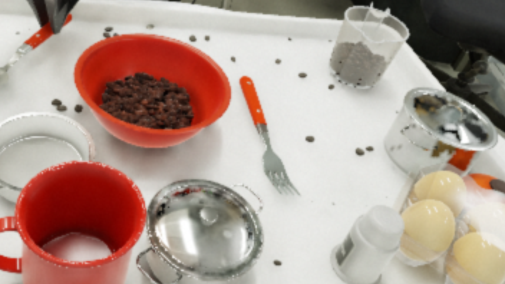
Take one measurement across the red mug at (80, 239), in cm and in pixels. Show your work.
Real span ≈ 10.2 cm
Edge pixels: (21, 189), (126, 279)
Apparent span = √((126 - 21)² + (279 - 189)²) = 138 px
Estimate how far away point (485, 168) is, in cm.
59.2
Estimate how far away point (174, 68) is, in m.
0.607
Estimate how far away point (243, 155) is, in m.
0.555
